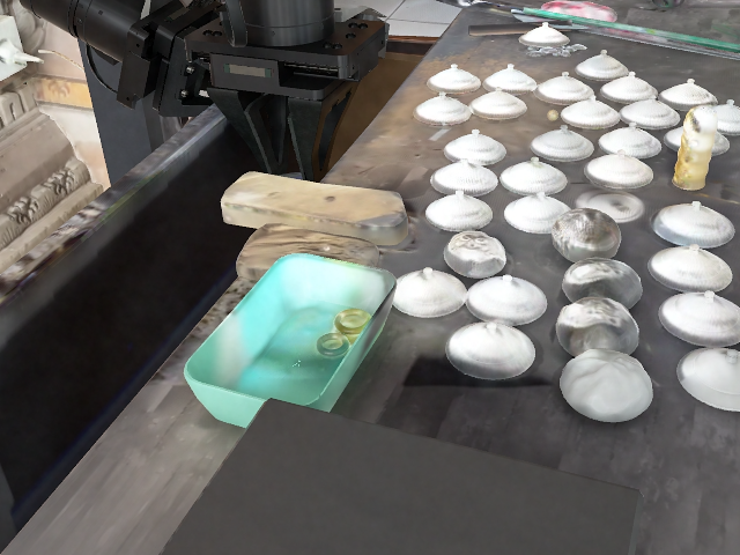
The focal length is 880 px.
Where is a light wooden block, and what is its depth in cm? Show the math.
Position in the image: (389, 211)
Endpoints: (223, 195), (408, 221)
Size in pixels = sqrt((408 - 223)**2 + (221 - 195)**2) = 187 px
Physical size ~ 8.2 cm
Depth = focal length * physical size / size in pixels = 880 * 8.2 / 187 = 38.6 cm
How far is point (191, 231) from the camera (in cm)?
51.1
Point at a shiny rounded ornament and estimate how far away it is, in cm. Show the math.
Position in the image: (592, 232)
Endpoints: (552, 237), (619, 230)
Size in pixels = sqrt((619 - 552)**2 + (237 - 230)**2) = 67 px
Physical size ~ 2.5 cm
Depth = focal length * physical size / size in pixels = 880 * 2.5 / 67 = 32.8 cm
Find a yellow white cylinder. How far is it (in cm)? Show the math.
Position in the image: (686, 171)
Endpoints: (686, 189), (704, 106)
Size in pixels = sqrt((704 - 686)**2 + (189 - 106)**2) = 85 px
Physical size ~ 3.7 cm
Depth = focal length * physical size / size in pixels = 880 * 3.7 / 85 = 38.3 cm
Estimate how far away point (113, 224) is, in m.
0.439
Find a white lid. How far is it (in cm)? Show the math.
Position in the image: (673, 228)
Endpoints: (651, 224), (732, 224)
Size in pixels = 732 - 651 = 81 px
Physical size ~ 3.2 cm
Depth = focal length * physical size / size in pixels = 880 * 3.2 / 81 = 34.8 cm
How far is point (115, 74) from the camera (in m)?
0.950
